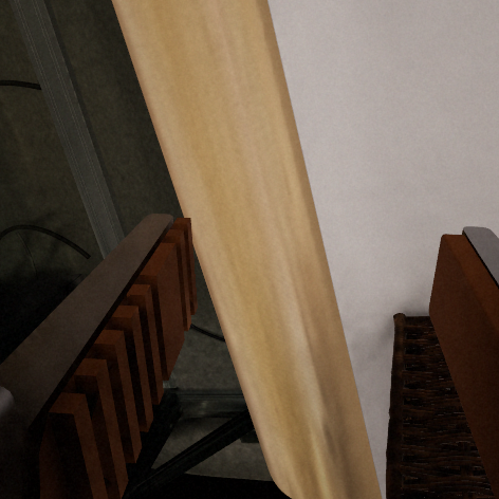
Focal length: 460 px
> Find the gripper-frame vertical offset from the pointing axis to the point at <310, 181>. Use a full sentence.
In the tool frame, the vertical correction needed to align with the point at <310, 181> is 5 centimeters down.
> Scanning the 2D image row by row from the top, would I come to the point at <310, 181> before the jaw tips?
Yes.
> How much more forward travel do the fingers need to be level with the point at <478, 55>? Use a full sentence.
Along where the gripper points, the separation between its tips and the point at <478, 55> is 16 centimeters.
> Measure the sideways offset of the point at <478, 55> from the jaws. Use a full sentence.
To line the gripper up with the point at <478, 55>, it needs to move 7 centimeters to the right.
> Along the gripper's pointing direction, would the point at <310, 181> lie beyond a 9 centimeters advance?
yes
